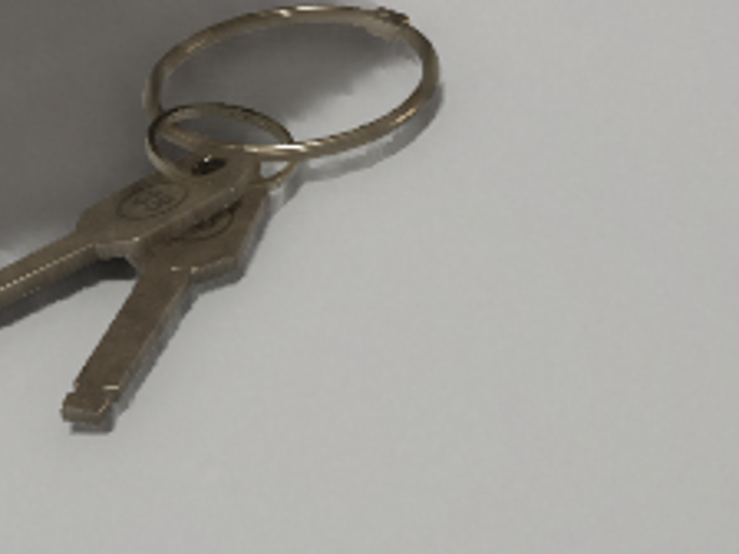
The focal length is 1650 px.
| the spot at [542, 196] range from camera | 20 cm |
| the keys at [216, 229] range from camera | 19 cm |
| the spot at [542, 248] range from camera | 19 cm |
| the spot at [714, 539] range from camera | 15 cm |
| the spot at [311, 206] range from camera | 20 cm |
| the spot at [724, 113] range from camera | 21 cm |
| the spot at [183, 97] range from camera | 22 cm |
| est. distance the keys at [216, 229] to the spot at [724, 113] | 6 cm |
